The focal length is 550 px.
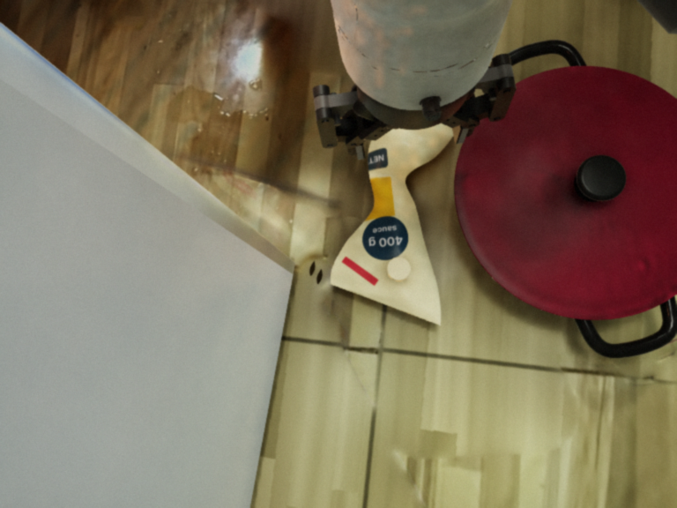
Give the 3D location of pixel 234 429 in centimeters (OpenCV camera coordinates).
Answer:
(-8.7, 14.7, 46.3)

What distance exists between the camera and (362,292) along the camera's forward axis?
0.597 m

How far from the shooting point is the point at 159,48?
705 millimetres

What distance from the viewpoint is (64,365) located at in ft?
0.662

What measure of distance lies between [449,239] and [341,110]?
0.959ft

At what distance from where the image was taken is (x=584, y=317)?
54.4cm

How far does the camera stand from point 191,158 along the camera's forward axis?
2.228 ft

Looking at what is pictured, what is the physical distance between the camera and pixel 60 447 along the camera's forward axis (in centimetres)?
20.7

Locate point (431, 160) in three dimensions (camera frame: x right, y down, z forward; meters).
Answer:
(0.110, -0.110, 0.652)

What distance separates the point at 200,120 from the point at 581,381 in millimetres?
539

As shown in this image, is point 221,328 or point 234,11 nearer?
point 221,328

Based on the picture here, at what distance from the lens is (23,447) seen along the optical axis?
185 mm

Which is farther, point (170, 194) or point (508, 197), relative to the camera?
point (508, 197)

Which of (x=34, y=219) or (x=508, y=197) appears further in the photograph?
(x=508, y=197)

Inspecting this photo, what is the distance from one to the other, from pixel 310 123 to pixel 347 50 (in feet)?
1.306

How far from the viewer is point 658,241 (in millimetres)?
540

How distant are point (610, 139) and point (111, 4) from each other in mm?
630

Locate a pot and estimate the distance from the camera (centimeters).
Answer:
(671, 310), 54.6 centimeters
